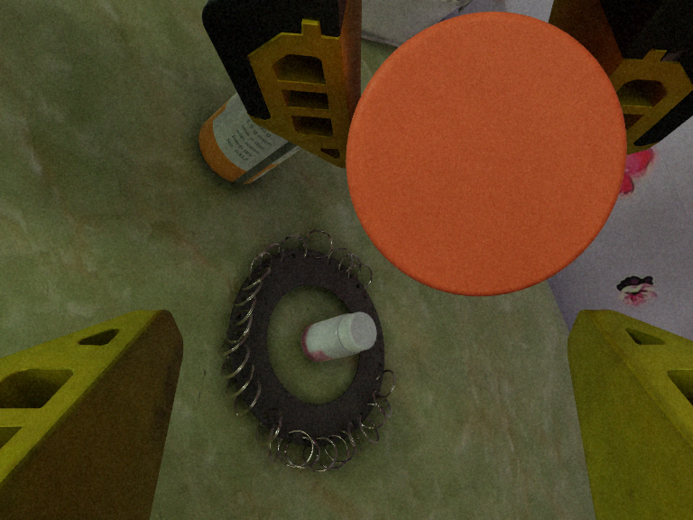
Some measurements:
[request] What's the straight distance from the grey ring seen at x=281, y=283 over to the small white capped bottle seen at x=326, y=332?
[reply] 1.9 inches.
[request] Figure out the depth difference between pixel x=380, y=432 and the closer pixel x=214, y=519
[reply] 3.9 inches.
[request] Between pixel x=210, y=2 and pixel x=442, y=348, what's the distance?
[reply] 16.3 inches.
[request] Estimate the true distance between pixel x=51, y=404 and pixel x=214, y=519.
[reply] 9.9 inches.
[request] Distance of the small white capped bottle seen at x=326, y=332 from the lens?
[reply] 13.5 inches.
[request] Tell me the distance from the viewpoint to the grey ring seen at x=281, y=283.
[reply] 14.1 inches.
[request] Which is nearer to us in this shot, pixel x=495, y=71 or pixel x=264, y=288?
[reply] Pixel x=495, y=71.
